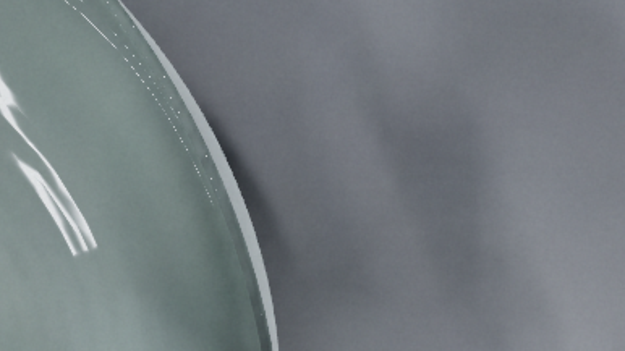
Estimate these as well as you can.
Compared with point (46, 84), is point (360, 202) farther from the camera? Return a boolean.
True
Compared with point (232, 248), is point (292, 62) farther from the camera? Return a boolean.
True
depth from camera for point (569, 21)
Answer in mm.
Approximately 98 mm
